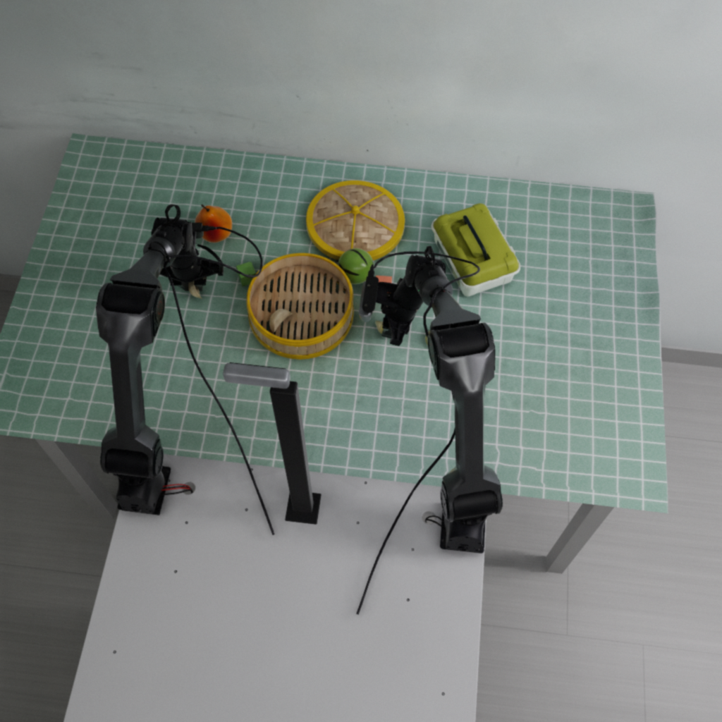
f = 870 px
**Question:** What's the camera's distance to the storage box @ (474,240), in feet? Answer in a sentence.
**Answer:** The z-distance from the camera to the storage box @ (474,240) is 6.0 feet.

**Question:** Depth reading at the woven bamboo steamer lid @ (359,224), in feet? Answer in a sentence.
**Answer:** The camera sees the woven bamboo steamer lid @ (359,224) at a depth of 6.2 feet.

**Question:** Please report the distance between the lens and the surface at (618,557). [feet] Answer in a sentence.
**Answer:** Measured from the camera, the surface at (618,557) is 7.7 feet away.

**Question:** Estimate the camera's range to the surface at (0,598). [feet] Answer in a sentence.
**Answer:** The distance between the camera and the surface at (0,598) comes out to 7.6 feet.

